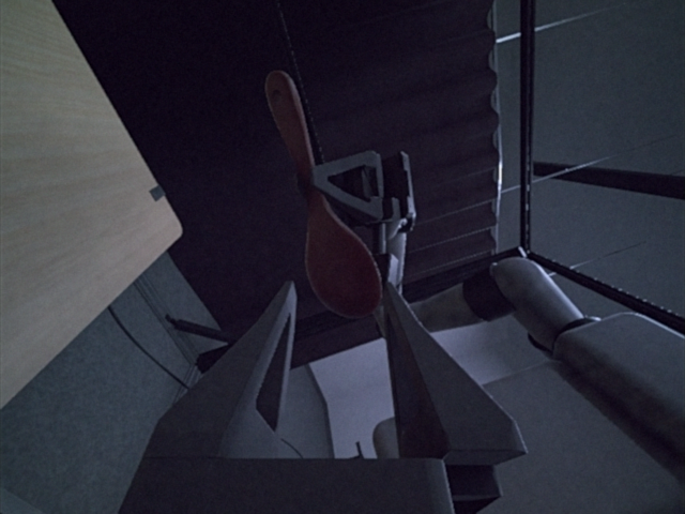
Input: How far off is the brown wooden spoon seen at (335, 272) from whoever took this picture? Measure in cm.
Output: 23.1
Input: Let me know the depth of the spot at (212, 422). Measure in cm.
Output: 6.6
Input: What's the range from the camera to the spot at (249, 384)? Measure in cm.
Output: 7.8
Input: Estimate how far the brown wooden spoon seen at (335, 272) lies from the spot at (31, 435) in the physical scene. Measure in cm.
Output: 103.2
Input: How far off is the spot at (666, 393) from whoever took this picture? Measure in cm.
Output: 27.8
